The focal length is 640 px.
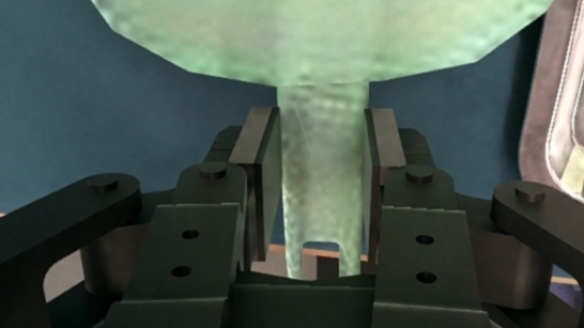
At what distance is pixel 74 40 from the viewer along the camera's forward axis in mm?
205

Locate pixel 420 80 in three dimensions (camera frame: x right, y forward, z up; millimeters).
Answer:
(42, 208, 27)

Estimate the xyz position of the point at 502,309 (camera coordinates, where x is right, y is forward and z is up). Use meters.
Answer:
(0.037, 0.111, -0.025)

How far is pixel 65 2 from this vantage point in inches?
7.82

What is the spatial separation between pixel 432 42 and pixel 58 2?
0.12 metres

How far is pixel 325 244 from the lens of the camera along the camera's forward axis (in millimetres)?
243

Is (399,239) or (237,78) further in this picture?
(237,78)

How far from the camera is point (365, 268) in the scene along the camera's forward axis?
1.394 feet

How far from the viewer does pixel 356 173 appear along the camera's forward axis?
16.3cm

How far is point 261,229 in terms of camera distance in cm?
12.9

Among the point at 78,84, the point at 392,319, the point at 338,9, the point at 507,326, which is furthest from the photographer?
the point at 78,84

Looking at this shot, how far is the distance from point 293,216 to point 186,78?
67 millimetres

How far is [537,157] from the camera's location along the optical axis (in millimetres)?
204

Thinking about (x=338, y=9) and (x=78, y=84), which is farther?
(x=78, y=84)

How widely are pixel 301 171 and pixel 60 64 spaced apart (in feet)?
0.31

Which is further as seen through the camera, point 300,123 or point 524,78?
point 524,78

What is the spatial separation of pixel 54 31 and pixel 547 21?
14.8cm

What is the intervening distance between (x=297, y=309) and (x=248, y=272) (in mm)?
12

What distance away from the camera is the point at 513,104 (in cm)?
21.1

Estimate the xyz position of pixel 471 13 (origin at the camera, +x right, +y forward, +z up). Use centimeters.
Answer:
(3.9, 13.9, 3.3)

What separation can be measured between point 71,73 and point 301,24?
0.329 feet

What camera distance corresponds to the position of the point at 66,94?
0.703ft

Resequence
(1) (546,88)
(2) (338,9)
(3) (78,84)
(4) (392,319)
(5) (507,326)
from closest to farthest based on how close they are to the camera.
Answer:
1. (4) (392,319)
2. (5) (507,326)
3. (2) (338,9)
4. (1) (546,88)
5. (3) (78,84)
